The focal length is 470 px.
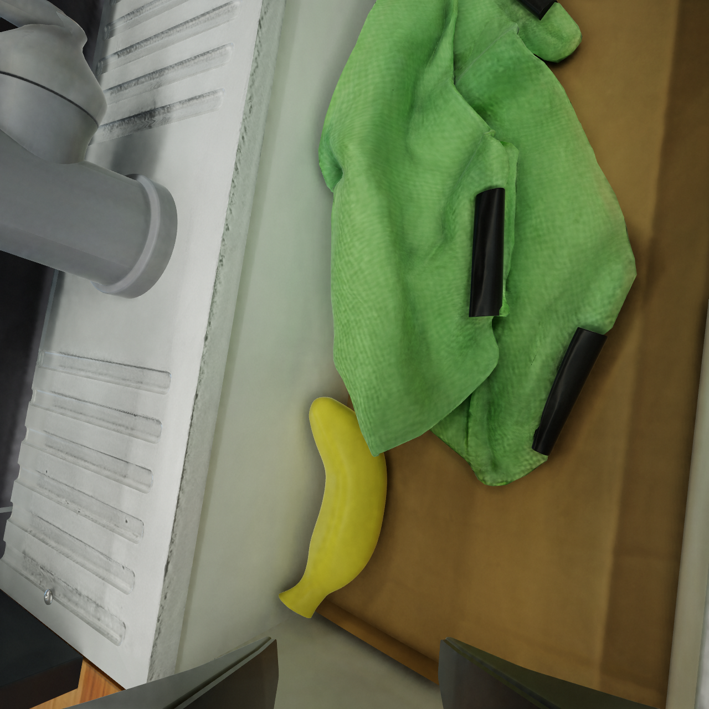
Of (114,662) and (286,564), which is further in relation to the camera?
(286,564)

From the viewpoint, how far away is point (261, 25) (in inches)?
6.84

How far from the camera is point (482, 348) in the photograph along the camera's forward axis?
184 millimetres

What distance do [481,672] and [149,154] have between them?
213 millimetres

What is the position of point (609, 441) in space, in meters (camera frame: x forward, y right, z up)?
(0.169, 0.092, -0.031)

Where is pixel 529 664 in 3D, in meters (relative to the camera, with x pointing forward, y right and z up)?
(0.173, 0.065, -0.115)

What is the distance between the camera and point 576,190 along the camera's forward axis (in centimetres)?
18.3

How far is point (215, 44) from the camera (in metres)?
0.184

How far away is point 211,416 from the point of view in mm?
171

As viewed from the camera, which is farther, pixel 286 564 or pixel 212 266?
pixel 286 564

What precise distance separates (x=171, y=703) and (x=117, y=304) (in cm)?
17.5

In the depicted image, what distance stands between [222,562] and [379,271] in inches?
5.12

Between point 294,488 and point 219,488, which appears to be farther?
point 294,488

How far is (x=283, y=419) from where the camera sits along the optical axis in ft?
0.687

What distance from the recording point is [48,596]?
0.634ft

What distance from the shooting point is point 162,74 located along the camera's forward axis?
0.204 metres

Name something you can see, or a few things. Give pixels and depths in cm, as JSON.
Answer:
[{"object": "green towel", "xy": [441, 180], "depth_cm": 20.5}, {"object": "yellow toy banana", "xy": [335, 536], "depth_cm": 20.2}]

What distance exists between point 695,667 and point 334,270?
0.157m
